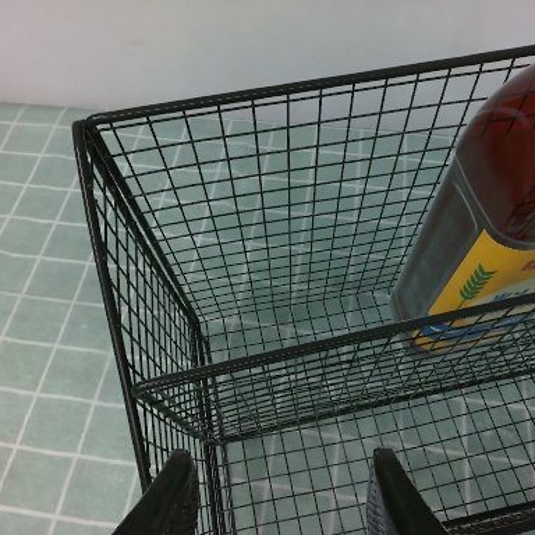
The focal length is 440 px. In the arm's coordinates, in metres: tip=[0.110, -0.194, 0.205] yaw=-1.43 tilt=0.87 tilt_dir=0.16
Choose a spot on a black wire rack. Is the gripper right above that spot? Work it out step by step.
Black wire rack: pixel (106, 167)
Where the gripper would land: (291, 491)
Error right in the image ≈ -0.071 m
Error up in the image ≈ 0.111 m
Image right, in the arm's axes = (cos(yaw), sin(yaw)) = (cos(-1.43), sin(-1.43)) = (0.140, -0.990)
Image up, in the arm's axes = (-sin(yaw), cos(yaw)) = (0.990, 0.140)
Move = error right × image right + error up × image up = -0.071 × (0.140, -0.990) + 0.111 × (0.990, 0.140) = (0.100, 0.086) m
New position = tip + move = (0.110, -0.194) + (0.100, 0.086) = (0.210, -0.108) m
Distance to move = √(0.100² + 0.086²) = 0.132 m
Lined up (within 0.02 m)? 0.132 ≥ 0.02, so no
